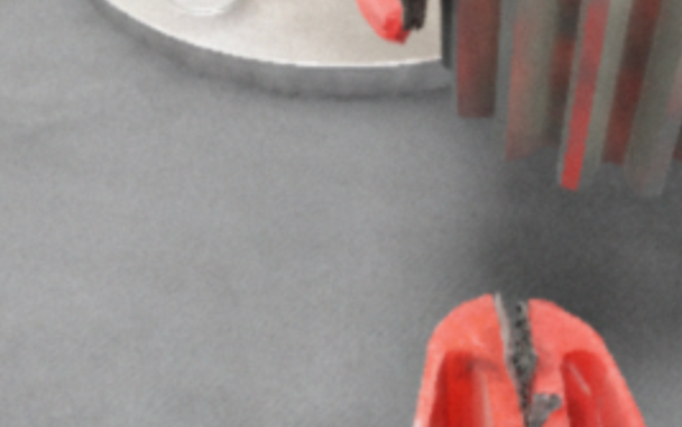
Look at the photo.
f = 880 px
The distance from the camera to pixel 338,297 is 14.8 centimeters.
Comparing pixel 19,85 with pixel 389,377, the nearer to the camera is pixel 389,377.
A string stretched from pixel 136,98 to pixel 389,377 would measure 8.1 centimeters.
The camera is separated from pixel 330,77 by 17.5 centimeters.
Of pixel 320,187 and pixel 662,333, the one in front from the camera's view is pixel 662,333.
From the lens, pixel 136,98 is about 18.3 centimeters away.
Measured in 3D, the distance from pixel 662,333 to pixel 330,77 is 8.0 centimeters.
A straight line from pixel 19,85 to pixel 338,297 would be 8.3 centimeters long.
